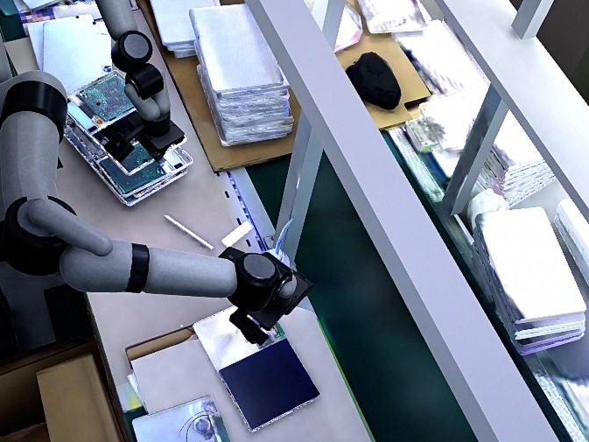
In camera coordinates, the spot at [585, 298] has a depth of six feet.
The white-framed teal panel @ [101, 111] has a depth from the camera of five feet.
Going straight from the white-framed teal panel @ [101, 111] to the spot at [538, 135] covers three feet.
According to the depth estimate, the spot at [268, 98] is six feet from the camera.
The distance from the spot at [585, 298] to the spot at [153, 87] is three feet.
